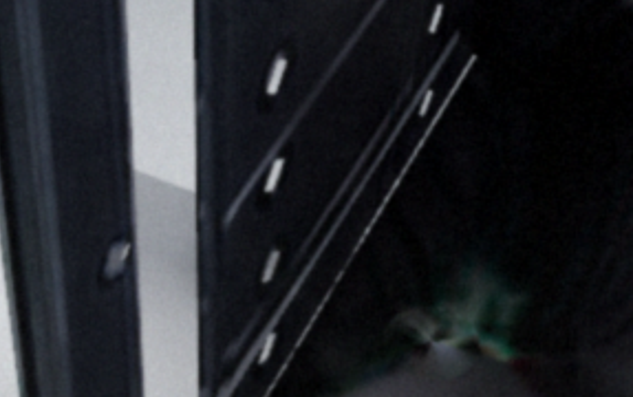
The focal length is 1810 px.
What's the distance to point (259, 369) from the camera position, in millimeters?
311mm

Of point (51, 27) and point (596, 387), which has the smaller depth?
Point (51, 27)

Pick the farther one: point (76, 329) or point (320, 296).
Point (320, 296)

